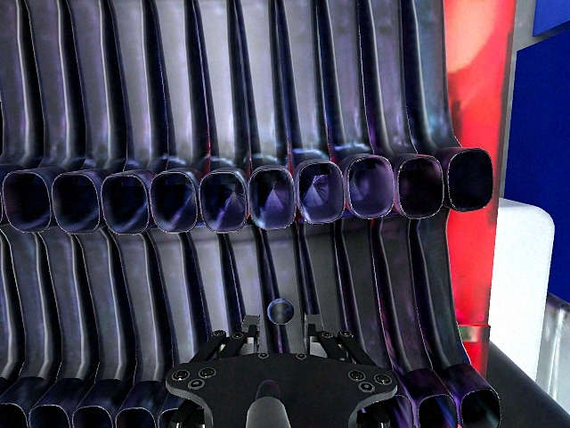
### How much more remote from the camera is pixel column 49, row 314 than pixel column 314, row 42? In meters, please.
0.035

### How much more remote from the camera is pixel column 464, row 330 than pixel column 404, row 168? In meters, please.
0.059

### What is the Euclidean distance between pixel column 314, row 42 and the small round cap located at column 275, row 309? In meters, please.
0.164

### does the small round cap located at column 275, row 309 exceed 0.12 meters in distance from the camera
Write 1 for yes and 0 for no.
1

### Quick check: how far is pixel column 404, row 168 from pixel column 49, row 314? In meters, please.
0.247

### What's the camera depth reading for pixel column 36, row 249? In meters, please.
0.219

